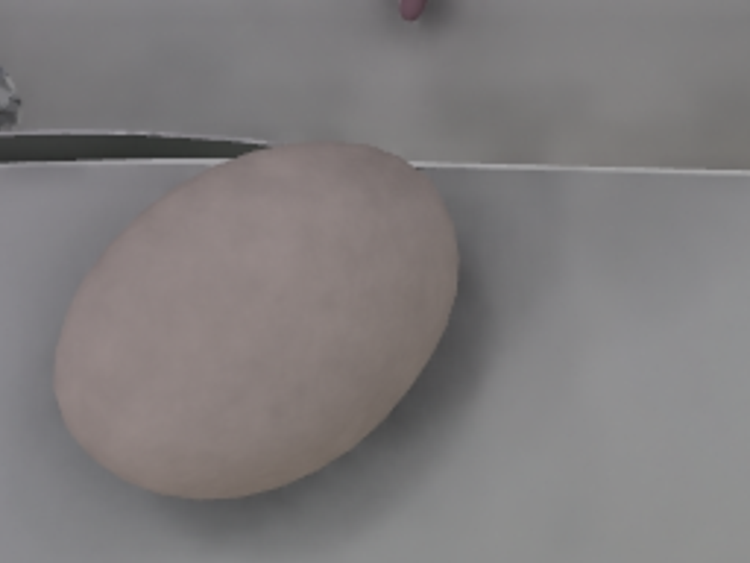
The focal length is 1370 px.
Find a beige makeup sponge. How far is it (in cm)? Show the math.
Pixel: (241, 312)
Endpoints: (110, 468), (412, 166)
Size in pixels = √((412 - 110)² + (468 - 166)²) = 427 px
True size ≈ 5.9 cm
Distance = focal length · true size / size in pixels = 1370 · 5.9 / 427 = 18.9 cm
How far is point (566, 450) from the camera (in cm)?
21.9
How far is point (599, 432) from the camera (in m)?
0.220
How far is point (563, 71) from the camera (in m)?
0.318
